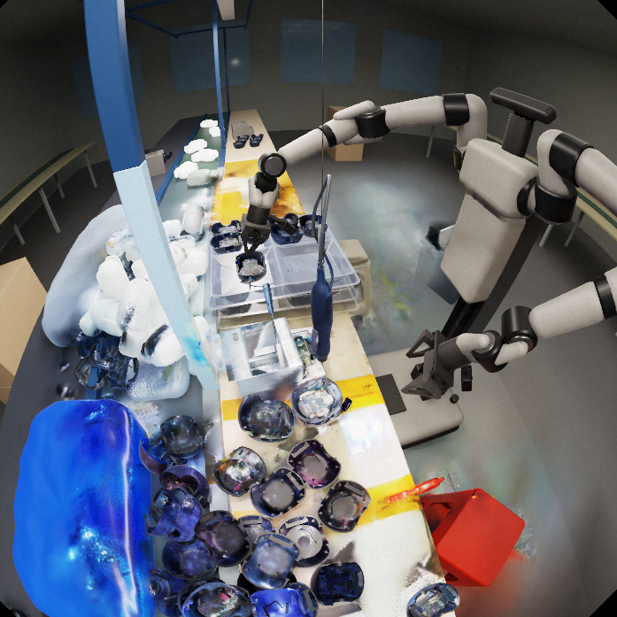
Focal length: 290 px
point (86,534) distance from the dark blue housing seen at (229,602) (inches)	11.5
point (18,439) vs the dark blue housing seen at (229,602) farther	point (18,439)
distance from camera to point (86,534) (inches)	12.0
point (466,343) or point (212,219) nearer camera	point (466,343)
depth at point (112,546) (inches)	12.1
